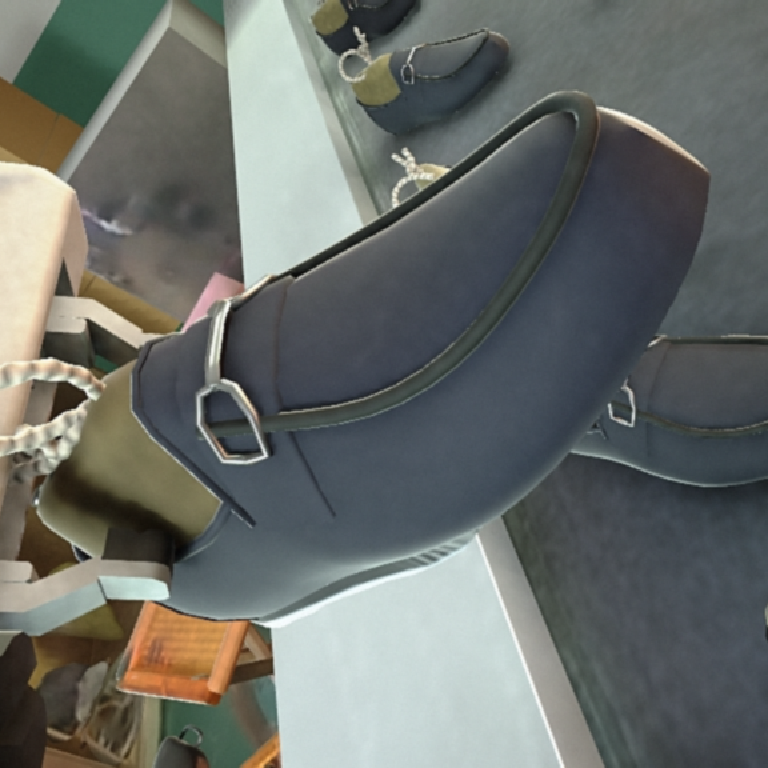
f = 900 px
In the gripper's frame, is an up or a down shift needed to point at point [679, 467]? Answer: To aim directly at point [679, 467], the end effector must shift, in its own frame, down.
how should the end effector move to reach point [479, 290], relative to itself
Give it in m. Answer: Move 0.017 m right, 0.012 m up and 0.101 m forward.
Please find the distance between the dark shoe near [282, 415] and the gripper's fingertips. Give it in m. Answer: About 0.119 m straight-line.
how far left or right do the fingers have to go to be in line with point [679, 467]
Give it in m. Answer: Best guess: 0.155 m right.
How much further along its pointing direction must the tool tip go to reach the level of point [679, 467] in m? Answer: Close to 0.350 m.
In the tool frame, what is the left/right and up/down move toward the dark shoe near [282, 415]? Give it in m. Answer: Aligning the claw with the dark shoe near [282, 415] in the tool frame takes 0.026 m left and 0.022 m down.
